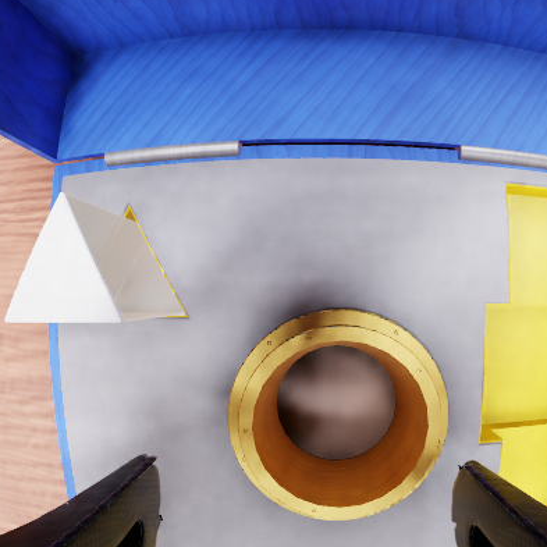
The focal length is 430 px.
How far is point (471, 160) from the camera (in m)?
0.11
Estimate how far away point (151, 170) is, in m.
0.11
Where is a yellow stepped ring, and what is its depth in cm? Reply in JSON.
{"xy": [362, 451], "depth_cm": 12.7}
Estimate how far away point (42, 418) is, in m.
0.14
